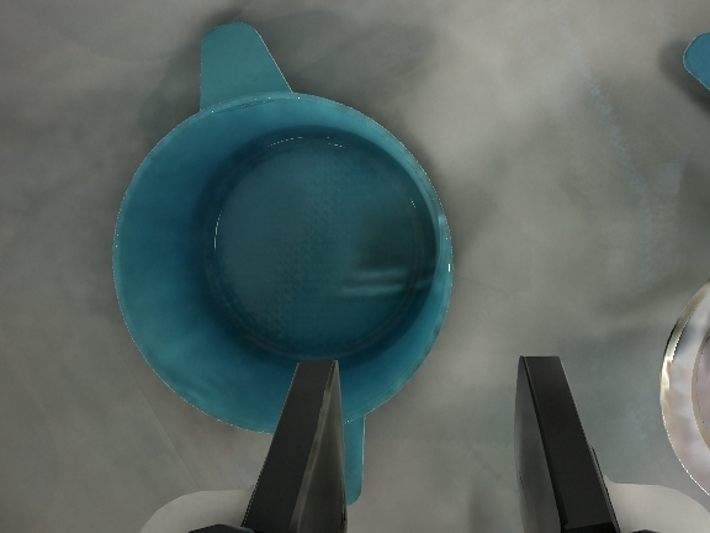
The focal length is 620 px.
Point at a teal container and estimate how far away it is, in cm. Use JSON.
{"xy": [263, 167], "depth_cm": 21.6}
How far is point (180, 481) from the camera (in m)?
0.217
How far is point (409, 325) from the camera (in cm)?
21.8
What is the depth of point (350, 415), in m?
0.176
